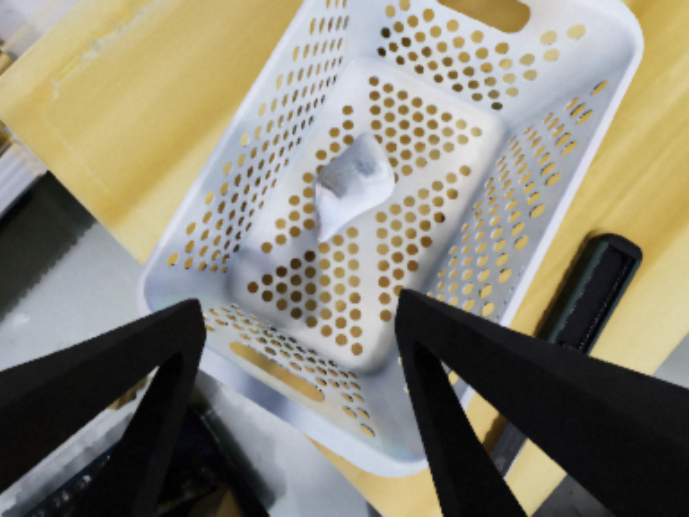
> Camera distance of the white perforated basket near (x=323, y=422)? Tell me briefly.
About 0.133 meters from the camera.
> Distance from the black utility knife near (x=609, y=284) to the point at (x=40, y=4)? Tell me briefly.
About 0.713 meters, straight-line.
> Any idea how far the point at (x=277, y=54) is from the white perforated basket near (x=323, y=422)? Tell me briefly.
Somewhere around 0.199 meters.
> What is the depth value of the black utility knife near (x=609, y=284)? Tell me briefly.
Close to 0.241 meters.
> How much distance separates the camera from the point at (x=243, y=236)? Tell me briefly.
The point at (x=243, y=236) sits about 0.209 meters away.
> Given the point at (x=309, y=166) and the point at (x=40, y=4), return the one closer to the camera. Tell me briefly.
The point at (x=309, y=166) is closer to the camera.
